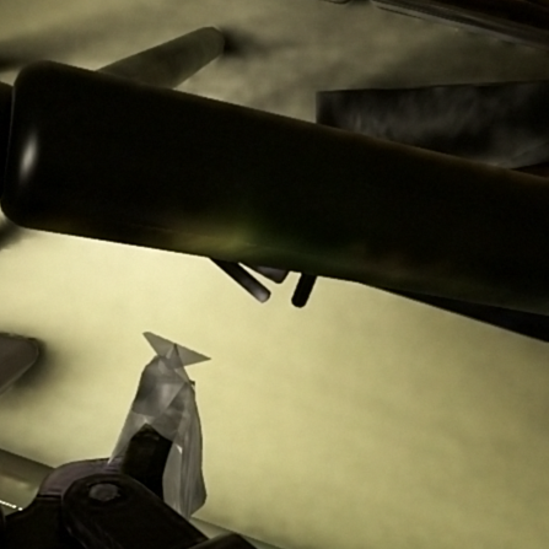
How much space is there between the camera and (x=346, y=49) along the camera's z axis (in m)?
0.270

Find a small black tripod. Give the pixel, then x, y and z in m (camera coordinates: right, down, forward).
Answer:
(120, 166), at (-0.015, -0.010, 0.079)

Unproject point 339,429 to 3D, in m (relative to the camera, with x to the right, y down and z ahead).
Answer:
(0.024, 0.056, 0.298)

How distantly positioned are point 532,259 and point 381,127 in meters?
0.097

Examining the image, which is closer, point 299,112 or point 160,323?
point 299,112

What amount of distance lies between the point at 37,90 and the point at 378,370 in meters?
0.227

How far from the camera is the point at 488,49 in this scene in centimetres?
26.3

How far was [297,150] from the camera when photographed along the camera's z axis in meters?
0.087

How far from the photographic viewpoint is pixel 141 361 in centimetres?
30.7

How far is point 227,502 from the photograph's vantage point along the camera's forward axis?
12.33 inches

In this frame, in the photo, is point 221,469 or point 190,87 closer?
point 190,87

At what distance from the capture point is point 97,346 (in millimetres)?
308

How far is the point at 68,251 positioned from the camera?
0.302 meters

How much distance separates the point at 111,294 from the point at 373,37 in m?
0.126

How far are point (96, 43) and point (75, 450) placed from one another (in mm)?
153

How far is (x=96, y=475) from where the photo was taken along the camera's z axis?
0.112 meters

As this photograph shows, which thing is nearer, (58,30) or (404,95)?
(404,95)

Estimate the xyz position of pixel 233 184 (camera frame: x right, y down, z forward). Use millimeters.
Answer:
(-4, -9, 84)
